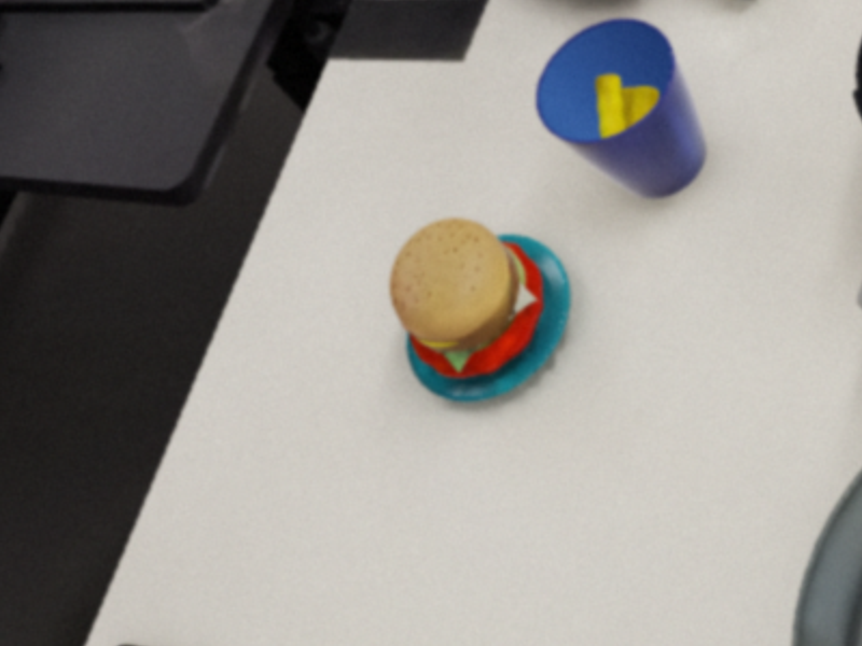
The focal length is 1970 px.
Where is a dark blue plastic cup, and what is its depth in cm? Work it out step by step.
Location: (673, 132)
Edge pixels: (562, 43), (702, 167)
Apparent size = sqrt((702 - 562)^2 + (167 - 43)^2) = 187 px
Actual size: about 9.9 cm
Distance from the camera = focal length * actual size / apparent size = 1970 * 9.9 / 187 = 104.3 cm
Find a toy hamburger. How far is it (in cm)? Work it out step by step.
Location: (445, 296)
Edge pixels: (449, 217), (449, 340)
Apparent size = 340 - 217 = 123 px
Actual size: about 6.6 cm
Distance from the camera = focal length * actual size / apparent size = 1970 * 6.6 / 123 = 105.7 cm
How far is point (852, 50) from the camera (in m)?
1.050
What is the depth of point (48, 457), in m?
2.260
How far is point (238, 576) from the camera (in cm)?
106.0
